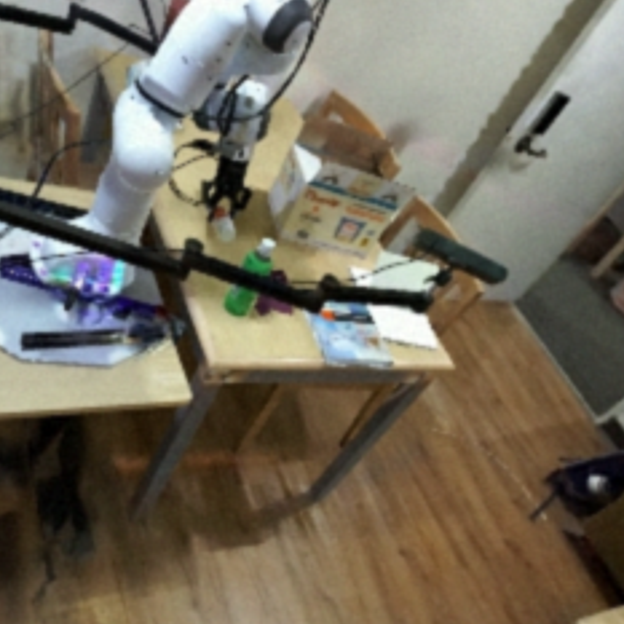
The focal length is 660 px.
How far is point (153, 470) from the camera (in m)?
1.803
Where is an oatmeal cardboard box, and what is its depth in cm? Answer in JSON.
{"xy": [349, 202], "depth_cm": 183.3}
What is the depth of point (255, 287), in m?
1.034
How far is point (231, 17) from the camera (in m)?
1.088
